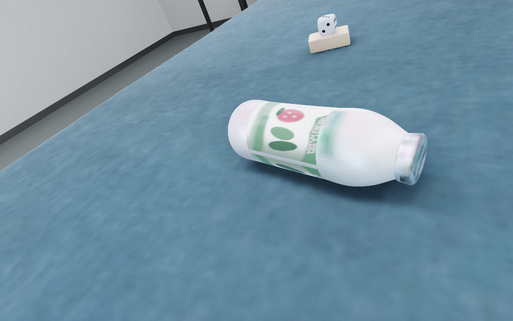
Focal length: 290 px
Side to side, the width of the white die at pixel column 328, row 25 is about 0.020 m.
The distance separating the cream block at pixel column 327, row 43 and the white die at pixel column 328, row 25 is roughly 0.018 m.
The depth of the white die at pixel column 328, row 25 is 0.304 m.
